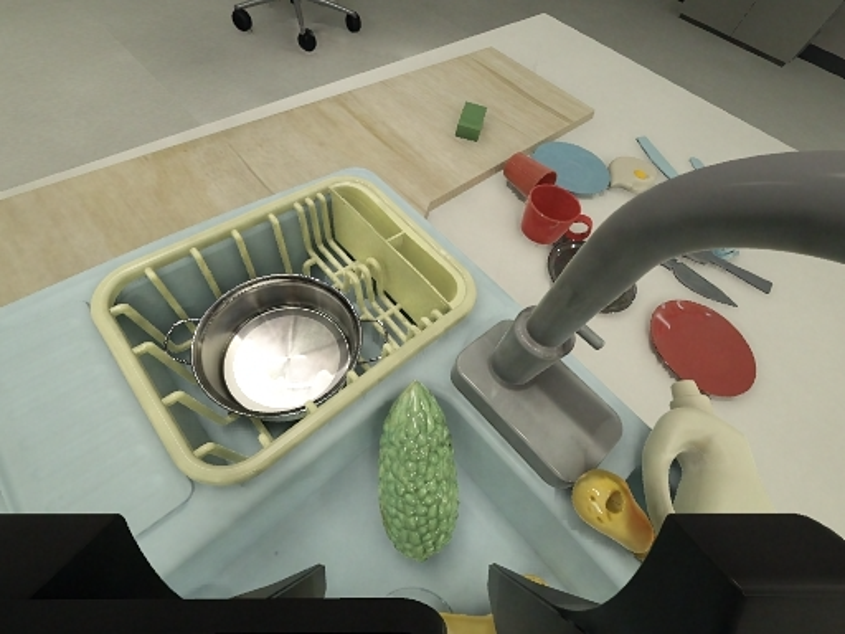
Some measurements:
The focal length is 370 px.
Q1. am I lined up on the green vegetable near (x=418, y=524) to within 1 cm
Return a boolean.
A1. false

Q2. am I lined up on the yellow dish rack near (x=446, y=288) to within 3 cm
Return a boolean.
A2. false

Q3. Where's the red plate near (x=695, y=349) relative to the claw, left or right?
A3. right

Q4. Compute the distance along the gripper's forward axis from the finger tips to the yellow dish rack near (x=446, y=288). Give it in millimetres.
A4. 137 mm

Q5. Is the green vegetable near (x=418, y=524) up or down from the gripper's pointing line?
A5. down

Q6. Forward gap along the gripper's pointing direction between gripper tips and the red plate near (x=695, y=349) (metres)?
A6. 0.231 m

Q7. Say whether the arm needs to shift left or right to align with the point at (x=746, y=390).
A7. right

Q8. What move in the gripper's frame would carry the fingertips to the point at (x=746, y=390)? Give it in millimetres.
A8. 307 mm right, 30 mm down, 199 mm forward

